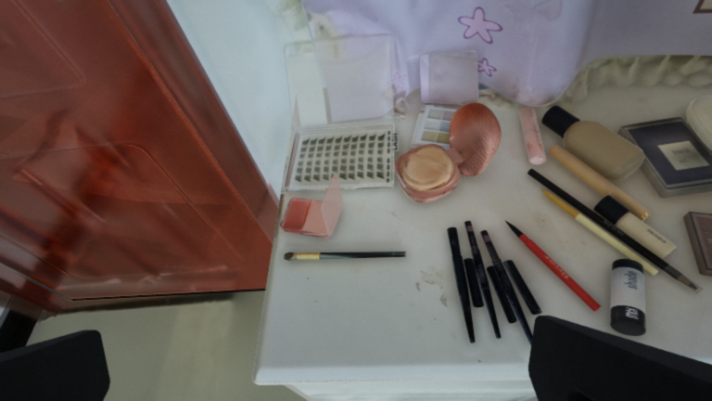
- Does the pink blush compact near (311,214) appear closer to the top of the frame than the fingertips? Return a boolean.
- True.
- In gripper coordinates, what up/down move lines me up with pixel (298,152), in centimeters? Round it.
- The up/down move of the end effector in its own frame that lines it up with pixel (298,152) is 3 cm down.
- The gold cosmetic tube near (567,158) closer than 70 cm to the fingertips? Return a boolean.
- true
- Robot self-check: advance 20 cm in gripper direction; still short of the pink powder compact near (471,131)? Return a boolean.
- true
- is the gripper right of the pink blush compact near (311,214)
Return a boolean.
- true
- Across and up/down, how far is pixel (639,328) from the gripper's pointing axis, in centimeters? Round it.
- To line the gripper up with pixel (639,328) in its own frame, it should move 24 cm to the right and 14 cm down.
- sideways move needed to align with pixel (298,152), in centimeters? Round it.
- About 7 cm to the left, I think.
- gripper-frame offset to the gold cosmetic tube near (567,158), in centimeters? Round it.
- In the gripper's own frame, the offset from the fingertips to the gold cosmetic tube near (567,158) is 24 cm to the right, 2 cm down and 36 cm forward.
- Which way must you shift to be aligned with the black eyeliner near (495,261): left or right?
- Right, that's it.
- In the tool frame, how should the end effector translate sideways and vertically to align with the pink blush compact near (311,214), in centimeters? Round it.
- Move the gripper 4 cm to the left and 9 cm down.
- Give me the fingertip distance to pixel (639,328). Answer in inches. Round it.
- About 14 in straight-line.
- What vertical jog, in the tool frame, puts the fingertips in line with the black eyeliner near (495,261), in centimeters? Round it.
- The gripper's vertical error to the black eyeliner near (495,261), expressed in its own frame, is 11 cm down.
